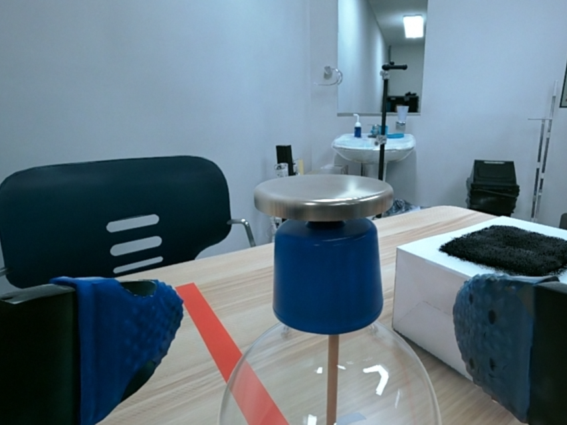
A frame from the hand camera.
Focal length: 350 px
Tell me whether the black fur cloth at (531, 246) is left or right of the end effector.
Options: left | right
right
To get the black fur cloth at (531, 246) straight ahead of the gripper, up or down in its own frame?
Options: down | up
down
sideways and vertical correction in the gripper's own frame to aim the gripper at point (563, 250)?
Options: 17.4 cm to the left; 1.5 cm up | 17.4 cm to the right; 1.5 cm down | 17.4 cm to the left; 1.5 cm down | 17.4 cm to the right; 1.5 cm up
17.4 cm to the right; 1.5 cm down
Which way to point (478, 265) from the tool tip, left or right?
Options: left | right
right
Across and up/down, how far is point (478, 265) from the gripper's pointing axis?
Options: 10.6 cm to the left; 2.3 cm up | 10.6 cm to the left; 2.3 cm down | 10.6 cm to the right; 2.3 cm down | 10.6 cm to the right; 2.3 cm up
10.6 cm to the right; 2.3 cm down
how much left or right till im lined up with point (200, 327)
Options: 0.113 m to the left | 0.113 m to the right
0.113 m to the left
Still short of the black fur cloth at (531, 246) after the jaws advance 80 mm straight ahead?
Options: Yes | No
Yes
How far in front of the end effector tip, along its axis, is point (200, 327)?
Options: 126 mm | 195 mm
195 mm
